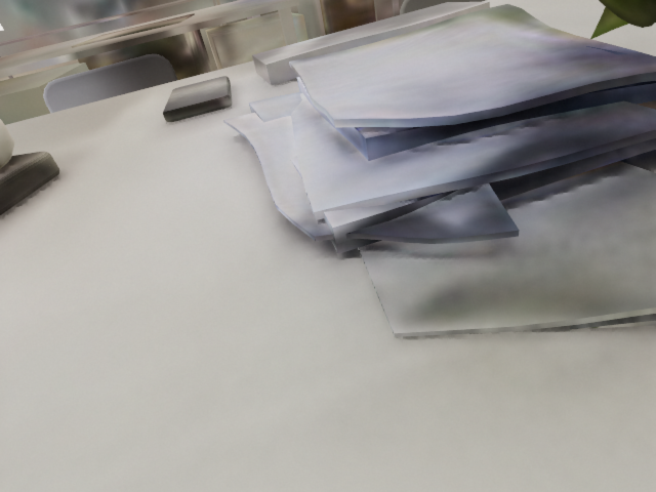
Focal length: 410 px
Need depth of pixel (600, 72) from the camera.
About 25.4 cm.
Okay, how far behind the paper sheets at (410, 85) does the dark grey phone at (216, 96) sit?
About 19.8 cm.
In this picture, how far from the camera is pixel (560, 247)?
About 17.8 cm.
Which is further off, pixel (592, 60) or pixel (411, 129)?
Pixel (592, 60).
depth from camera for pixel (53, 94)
About 131.6 cm.
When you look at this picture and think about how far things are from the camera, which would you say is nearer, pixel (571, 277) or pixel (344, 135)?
Pixel (571, 277).
